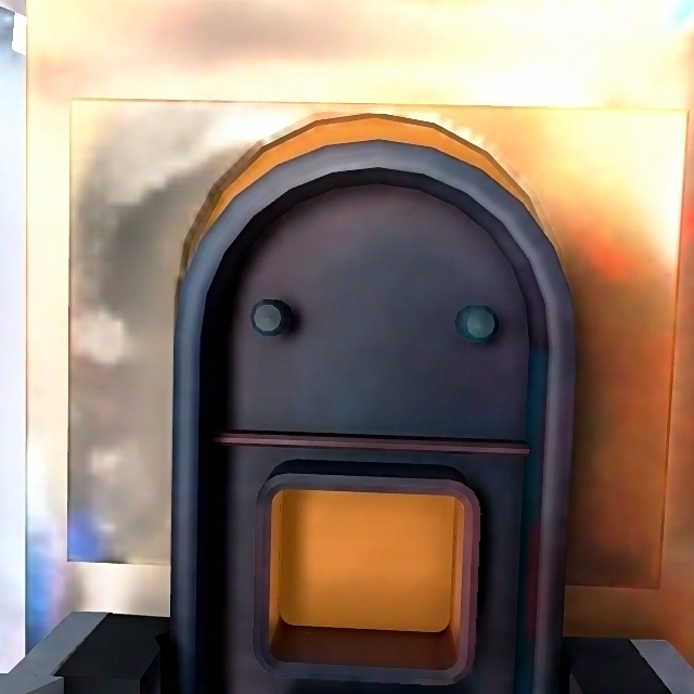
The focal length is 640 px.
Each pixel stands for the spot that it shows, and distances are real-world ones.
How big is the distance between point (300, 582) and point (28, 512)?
42 mm

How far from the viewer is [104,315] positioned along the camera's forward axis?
85 mm

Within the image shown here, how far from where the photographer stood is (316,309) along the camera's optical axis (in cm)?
8.4

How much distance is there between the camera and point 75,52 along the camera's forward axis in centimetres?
9.0

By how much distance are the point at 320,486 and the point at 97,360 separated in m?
0.035

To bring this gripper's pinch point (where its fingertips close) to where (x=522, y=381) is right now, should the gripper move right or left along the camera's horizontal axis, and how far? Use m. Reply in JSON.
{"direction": "right", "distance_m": 0.021}

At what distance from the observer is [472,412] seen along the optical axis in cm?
8.4

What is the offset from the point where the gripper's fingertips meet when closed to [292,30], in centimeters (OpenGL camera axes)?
(-1.0, 8.8, -0.3)

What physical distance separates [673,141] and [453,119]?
0.091 ft

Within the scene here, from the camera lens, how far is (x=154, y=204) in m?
0.084

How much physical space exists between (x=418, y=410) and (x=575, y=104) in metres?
0.047

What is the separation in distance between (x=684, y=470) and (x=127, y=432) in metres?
0.078

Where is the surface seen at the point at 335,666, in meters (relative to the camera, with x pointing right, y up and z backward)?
(-0.001, -0.040, -0.079)

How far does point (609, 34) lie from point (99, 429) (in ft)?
0.288

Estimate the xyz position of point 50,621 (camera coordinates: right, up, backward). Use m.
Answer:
(-0.044, -0.041, -0.095)

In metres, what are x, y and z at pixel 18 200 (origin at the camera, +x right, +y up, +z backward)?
(-0.084, 0.038, -0.164)

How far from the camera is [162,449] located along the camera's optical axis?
8.6cm

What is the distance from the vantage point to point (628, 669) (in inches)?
2.85

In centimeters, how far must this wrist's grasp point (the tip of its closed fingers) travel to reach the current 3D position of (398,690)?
0.6

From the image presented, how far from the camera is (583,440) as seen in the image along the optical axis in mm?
83

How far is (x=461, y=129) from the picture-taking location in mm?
82
